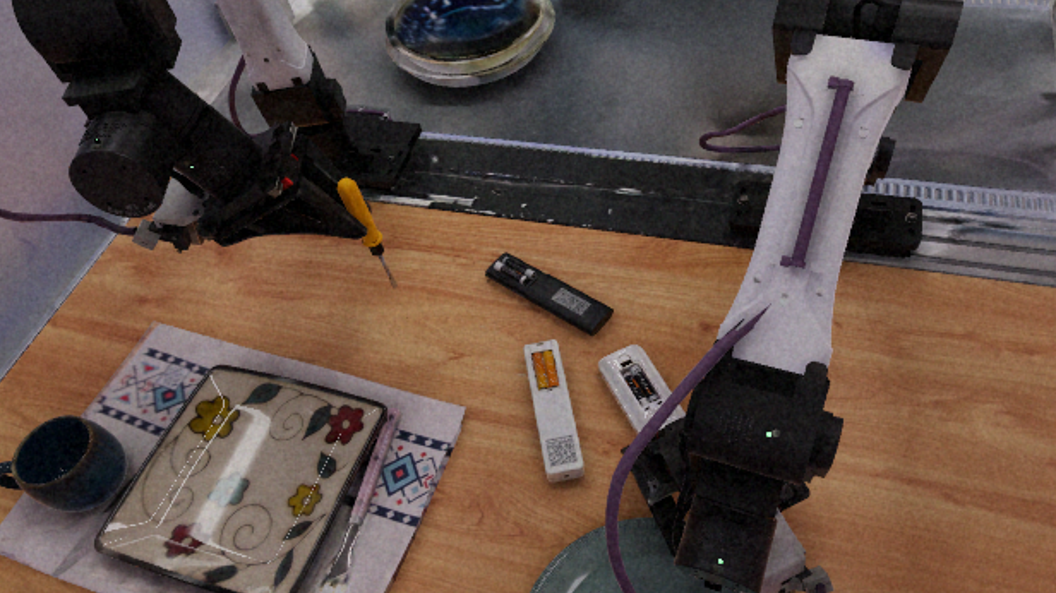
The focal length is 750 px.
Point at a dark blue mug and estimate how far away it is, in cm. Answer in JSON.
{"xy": [64, 446], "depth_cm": 75.6}
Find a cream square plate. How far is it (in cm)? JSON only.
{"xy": [287, 455], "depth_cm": 73.3}
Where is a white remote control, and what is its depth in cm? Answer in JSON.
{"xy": [628, 357], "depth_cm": 74.2}
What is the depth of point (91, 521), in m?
0.727
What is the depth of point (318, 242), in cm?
91.5
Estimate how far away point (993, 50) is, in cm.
96.8
